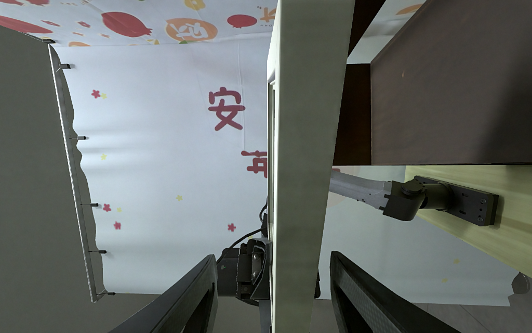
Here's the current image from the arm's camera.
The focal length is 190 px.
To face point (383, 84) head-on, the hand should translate 19.9 centimetres right and 10.8 centimetres up.
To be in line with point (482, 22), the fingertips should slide 19.1 centimetres right.
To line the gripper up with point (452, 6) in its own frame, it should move 19.2 centimetres right and 17.2 centimetres up.
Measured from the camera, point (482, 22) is 16.8 centimetres away.
